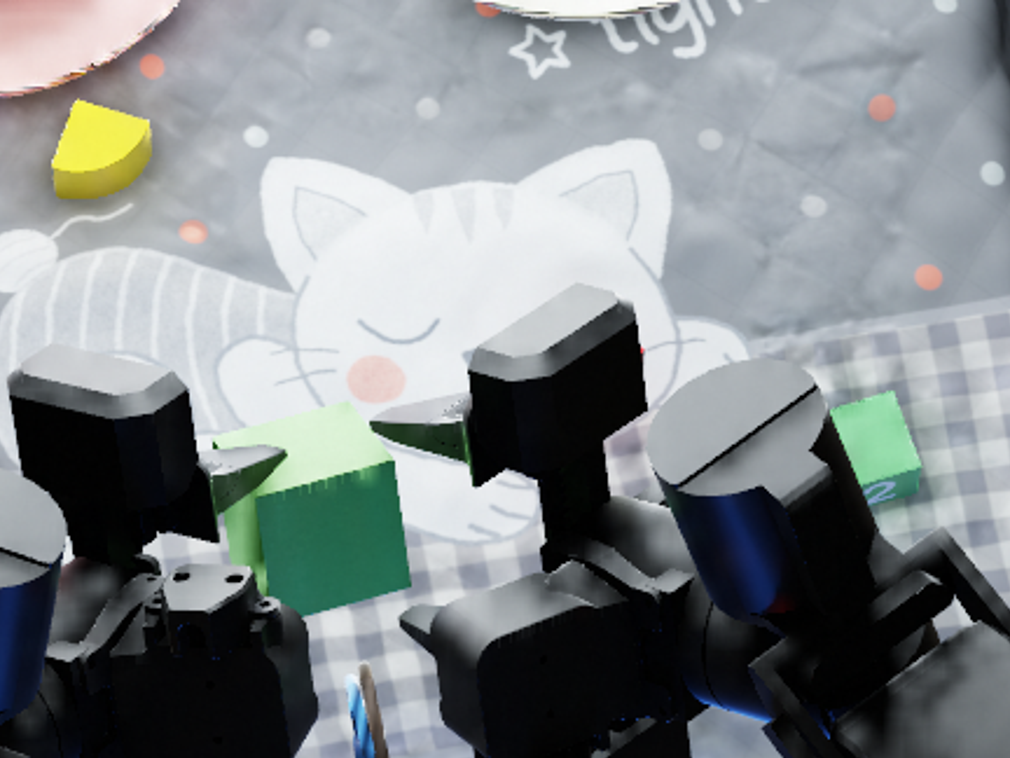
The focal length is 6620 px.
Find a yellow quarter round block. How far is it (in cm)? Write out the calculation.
Pixel: (108, 153)
Edge pixels: (90, 198), (115, 112)
Apparent size = √((115 - 90)² + (198 - 112)²) = 90 px
Actual size ≈ 3.5 cm
Distance from the camera = focal length × actual size / apparent size = 6620 × 3.5 / 90 = 257.4 cm
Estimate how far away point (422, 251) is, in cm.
242.3
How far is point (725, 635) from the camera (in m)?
2.087
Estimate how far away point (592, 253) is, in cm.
242.2
